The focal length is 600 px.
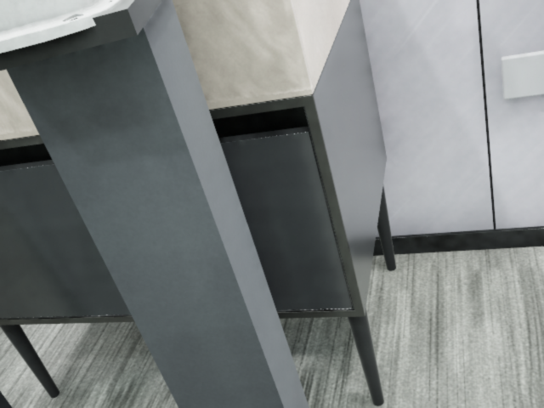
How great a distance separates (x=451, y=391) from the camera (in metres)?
1.103

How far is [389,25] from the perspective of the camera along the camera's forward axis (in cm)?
117.2

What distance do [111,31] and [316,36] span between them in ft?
1.249

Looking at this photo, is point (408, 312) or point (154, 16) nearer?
point (154, 16)

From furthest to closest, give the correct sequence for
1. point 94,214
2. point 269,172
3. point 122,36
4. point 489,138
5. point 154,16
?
point 489,138 > point 269,172 > point 94,214 > point 154,16 > point 122,36

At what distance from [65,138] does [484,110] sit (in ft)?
2.942

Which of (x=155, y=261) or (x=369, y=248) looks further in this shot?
(x=369, y=248)

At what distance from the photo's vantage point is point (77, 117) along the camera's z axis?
59.3cm

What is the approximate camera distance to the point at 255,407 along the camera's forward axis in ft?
2.684

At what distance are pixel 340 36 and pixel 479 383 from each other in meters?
0.668

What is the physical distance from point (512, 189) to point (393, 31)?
0.439 metres

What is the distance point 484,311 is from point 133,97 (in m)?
0.933

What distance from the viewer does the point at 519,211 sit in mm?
1334

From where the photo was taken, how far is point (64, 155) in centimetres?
61.6

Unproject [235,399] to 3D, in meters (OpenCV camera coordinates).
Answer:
(-0.050, 0.262, 0.810)

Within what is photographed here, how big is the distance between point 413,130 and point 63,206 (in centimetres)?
72.9

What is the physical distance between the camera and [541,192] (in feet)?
4.254

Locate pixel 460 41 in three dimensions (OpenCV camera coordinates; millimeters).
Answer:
(361, -312, 1158)

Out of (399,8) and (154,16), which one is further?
(399,8)

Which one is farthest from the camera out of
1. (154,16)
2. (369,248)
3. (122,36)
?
(369,248)

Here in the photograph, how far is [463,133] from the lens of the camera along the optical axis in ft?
4.141

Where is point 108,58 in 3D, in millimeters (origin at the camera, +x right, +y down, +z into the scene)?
(-152, -135, 560)

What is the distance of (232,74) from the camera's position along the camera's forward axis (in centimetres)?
75.8
